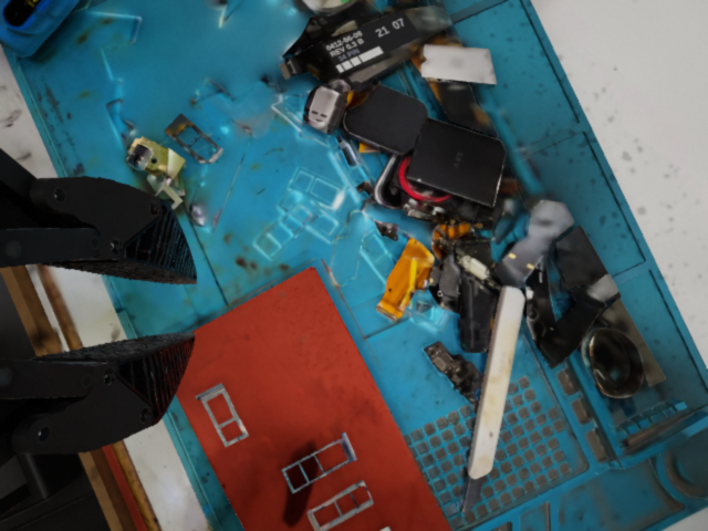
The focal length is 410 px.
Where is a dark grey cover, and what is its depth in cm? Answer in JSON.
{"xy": [387, 106], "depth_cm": 24.0}
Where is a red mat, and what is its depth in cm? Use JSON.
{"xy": [293, 344], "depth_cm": 23.5}
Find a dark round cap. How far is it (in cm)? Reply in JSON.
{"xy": [604, 366], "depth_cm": 23.9}
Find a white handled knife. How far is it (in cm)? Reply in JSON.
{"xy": [488, 446], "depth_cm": 23.4}
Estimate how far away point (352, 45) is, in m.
0.240
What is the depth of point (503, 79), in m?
0.250
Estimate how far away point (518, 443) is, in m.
0.243
